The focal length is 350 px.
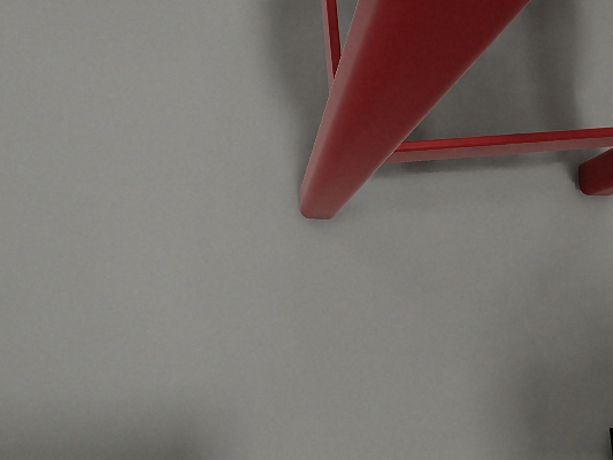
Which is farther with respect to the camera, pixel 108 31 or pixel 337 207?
pixel 108 31

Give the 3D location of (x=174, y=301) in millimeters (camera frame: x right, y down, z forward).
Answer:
(-121, 66, 326)

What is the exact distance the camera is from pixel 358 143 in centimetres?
15.3

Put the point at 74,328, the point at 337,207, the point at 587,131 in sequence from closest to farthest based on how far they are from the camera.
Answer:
the point at 587,131 < the point at 337,207 < the point at 74,328

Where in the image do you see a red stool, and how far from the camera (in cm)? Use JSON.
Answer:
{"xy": [387, 86], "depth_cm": 10.9}

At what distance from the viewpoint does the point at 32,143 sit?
332mm

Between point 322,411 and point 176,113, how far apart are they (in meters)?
0.311

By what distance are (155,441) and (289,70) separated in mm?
365

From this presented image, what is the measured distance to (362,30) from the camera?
10.2 centimetres

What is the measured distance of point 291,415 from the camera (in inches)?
12.63

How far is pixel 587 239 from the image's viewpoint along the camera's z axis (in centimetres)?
33.3

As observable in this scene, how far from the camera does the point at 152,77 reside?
33.7 cm

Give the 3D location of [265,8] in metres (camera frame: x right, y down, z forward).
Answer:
(-0.040, -0.217, 0.342)

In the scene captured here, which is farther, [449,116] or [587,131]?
[449,116]

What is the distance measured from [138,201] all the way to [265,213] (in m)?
0.117

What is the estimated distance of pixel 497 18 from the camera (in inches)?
3.15

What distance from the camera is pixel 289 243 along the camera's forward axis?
0.330 m

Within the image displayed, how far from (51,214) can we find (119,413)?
0.190 meters
